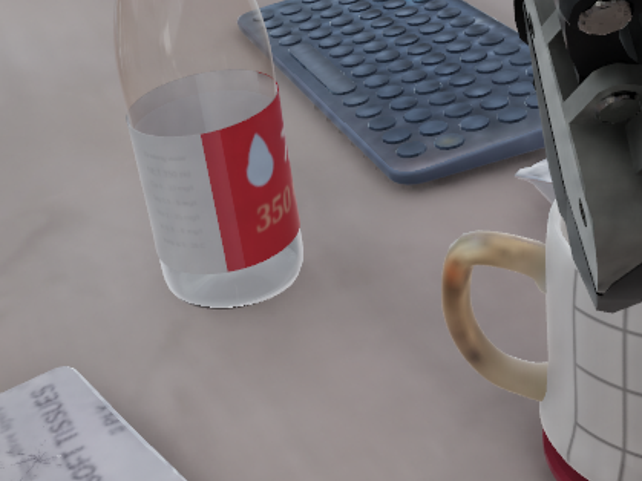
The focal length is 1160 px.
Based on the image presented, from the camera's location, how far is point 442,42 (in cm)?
63.8

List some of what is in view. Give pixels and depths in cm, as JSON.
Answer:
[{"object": "white packet", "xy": [14, 474], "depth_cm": 35.3}, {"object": "clear water bottle", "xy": [172, 26], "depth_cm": 39.5}, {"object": "blue keyboard", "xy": [437, 48], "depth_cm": 63.4}]

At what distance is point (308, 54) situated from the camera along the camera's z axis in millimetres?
659

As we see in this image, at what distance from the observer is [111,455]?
35.9 centimetres

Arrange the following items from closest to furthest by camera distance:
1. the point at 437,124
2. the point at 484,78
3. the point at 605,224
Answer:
1. the point at 605,224
2. the point at 437,124
3. the point at 484,78

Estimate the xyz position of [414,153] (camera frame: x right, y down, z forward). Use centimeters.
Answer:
(4.2, -3.9, 53.2)

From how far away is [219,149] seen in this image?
415 mm

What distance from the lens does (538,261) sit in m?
0.327

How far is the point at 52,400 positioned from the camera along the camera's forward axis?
38.6cm

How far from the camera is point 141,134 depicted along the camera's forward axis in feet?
1.379

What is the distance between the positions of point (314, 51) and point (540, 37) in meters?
0.462

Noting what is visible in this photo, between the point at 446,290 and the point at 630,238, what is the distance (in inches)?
5.75

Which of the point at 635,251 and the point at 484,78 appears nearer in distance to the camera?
the point at 635,251

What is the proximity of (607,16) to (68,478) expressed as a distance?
0.243 m

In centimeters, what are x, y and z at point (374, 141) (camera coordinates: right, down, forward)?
(2.5, -4.7, 55.3)

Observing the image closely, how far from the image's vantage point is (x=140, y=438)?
14.43 inches
